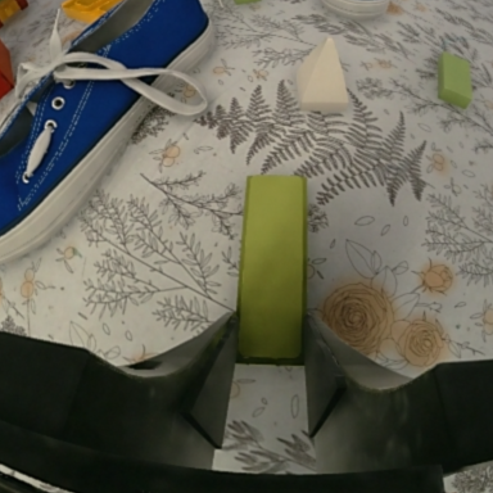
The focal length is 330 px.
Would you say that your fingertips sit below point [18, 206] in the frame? Yes
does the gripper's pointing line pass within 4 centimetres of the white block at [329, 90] No
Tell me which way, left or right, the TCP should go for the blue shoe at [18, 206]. Left
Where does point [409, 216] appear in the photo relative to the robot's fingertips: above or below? Above
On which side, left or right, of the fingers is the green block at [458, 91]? Right
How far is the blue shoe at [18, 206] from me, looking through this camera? 15.8 centimetres
